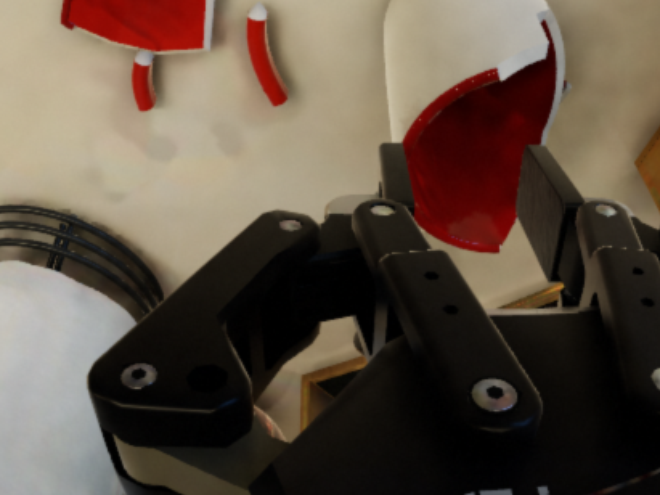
Depth estimate for the black wire rack located at x=68, y=235, please. about 37.0cm
What is the direct line distance between the black wire rack located at x=68, y=235 and the surface at x=285, y=344? about 29.4cm
Which one is less deep in the scene, the surface at x=437, y=246 or the surface at x=448, y=87? the surface at x=448, y=87
What depth would a depth sensor at the camera report for the surface at x=135, y=156? about 34.6cm
What depth does the camera see the surface at x=519, y=314 at? about 10.0cm
In this picture, how far from the camera is the surface at x=578, y=283? about 12.9cm
Give an estimate of the distance between the surface at x=519, y=314 and the surface at x=578, y=283. about 3.7cm
